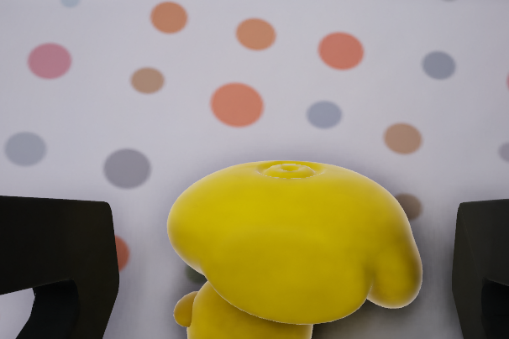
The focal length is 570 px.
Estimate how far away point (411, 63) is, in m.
0.109
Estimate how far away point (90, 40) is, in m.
0.110
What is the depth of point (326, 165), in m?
0.089
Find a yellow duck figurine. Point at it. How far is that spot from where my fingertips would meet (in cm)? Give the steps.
Where the fingertips would meet: at (285, 246), depth ≈ 8.7 cm
Yellow duck figurine: at (356, 247), depth ≈ 7.4 cm
Ahead = object depth - fingertip depth = 7.4 - 8.7 = -1.3 cm
Right of the fingertips ≈ 1.0 cm
Down from the fingertips ≈ -0.1 cm
Total distance = √(ahead² + right² + down²) = √((-1.3)² + 1.0² + (-0.1)²) = 1.6 cm
